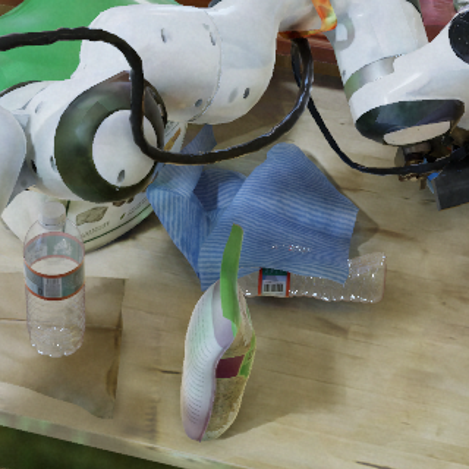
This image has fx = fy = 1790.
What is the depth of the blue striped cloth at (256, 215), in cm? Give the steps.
True size ~ 23.2 cm
Endpoints: (159, 221), (358, 210)
Size in the image = sqrt((358 - 159)**2 + (221 - 210)**2) = 199 px
Distance from the camera = focal length * true size / size in the image = 1790 * 23.2 / 199 = 208.7 cm
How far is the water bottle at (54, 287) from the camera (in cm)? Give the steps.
True size ~ 6.3 cm
Endpoints: (25, 287), (84, 287)
Size in the image = 84 - 25 = 59 px
Distance from the camera = focal length * true size / size in the image = 1790 * 6.3 / 59 = 191.1 cm
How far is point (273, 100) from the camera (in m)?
2.252
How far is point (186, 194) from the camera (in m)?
2.046
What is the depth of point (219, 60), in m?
1.673
